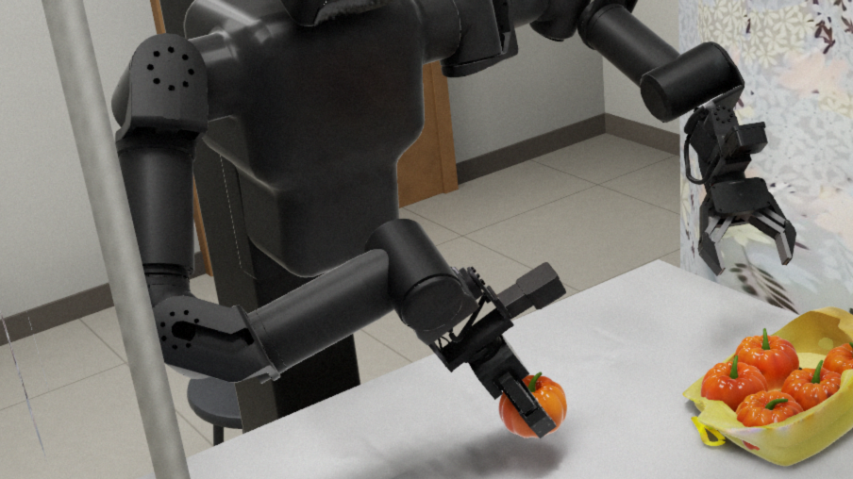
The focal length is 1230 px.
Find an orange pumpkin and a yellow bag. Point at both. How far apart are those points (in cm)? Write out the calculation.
Orange pumpkin: pixel (746, 412), depth ≈ 154.3 cm
Yellow bag: pixel (808, 441), depth ≈ 152.3 cm
Offset in the image plane ≈ 7.8 cm
Depth offset = 154.3 − 152.3 = 2.0 cm
Distance = √(offset in the image plane² + depth offset²) = √(7.8² + 2.0²) = 8.1 cm
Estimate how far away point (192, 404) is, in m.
2.393
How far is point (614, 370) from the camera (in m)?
1.783
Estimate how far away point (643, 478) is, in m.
1.538
